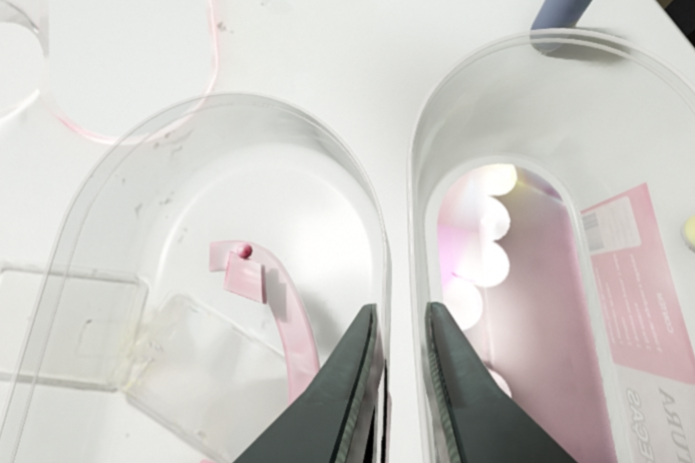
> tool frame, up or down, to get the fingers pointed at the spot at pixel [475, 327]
The gripper should go down.
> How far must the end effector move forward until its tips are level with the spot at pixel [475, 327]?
Around 33 mm forward.
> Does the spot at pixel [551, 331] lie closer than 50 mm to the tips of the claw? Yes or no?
No.
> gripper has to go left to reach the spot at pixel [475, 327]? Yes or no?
No.
